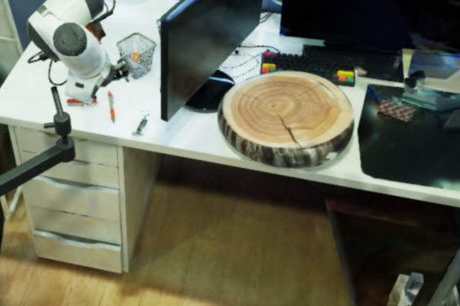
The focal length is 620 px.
**Could a parallel gripper set to 0.58 ft close around the wood slice at pixel (x=320, y=131)? Answer yes or no.**
no

**What's the distance to the patterned pouch at pixel (x=385, y=112) from the camera position, in feet? A rough figure will do.**
6 ft

**I'd like to know the distance between the wood slice at pixel (x=320, y=131) and the patterned pouch at pixel (x=385, y=112). Give it in feet. A rough figure will do.**
1 ft

